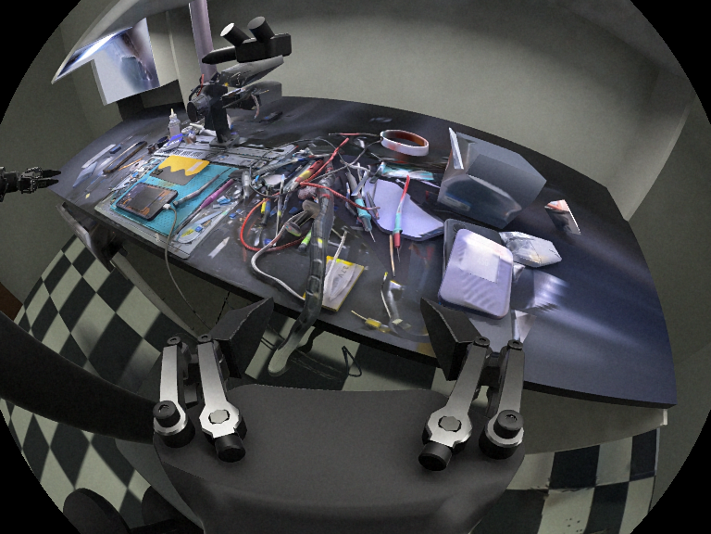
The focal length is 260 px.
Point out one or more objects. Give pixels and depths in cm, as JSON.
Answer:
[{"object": "thick black hose", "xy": [315, 277], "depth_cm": 24.4}, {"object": "grey base plate", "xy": [191, 247], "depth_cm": 31.2}, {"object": "grey angular box", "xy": [505, 181], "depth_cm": 31.0}, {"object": "turquoise red test probe", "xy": [398, 219], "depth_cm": 33.6}, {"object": "black microscope", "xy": [252, 53], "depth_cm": 29.9}]

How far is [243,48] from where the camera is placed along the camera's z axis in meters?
0.295

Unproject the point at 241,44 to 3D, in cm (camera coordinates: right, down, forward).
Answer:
(-18.4, -35.8, 28.8)

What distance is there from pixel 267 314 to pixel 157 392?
3.172 feet

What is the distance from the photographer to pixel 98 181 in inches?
18.75

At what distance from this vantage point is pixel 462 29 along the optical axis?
422 mm

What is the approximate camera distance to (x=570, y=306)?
0.272 meters

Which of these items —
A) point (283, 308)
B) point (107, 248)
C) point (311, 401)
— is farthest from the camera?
point (107, 248)

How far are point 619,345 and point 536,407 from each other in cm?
51.1

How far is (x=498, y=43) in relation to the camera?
410mm

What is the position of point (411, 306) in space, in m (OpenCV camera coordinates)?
(0.060, 0.042, 0.274)

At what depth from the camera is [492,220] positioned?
35.3 cm

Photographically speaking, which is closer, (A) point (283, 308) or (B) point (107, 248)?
(A) point (283, 308)

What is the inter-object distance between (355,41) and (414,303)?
71.8 centimetres

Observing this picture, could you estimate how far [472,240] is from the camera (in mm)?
284

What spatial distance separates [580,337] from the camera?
0.798ft

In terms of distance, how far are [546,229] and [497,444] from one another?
17.74 inches

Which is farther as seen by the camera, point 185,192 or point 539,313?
point 185,192
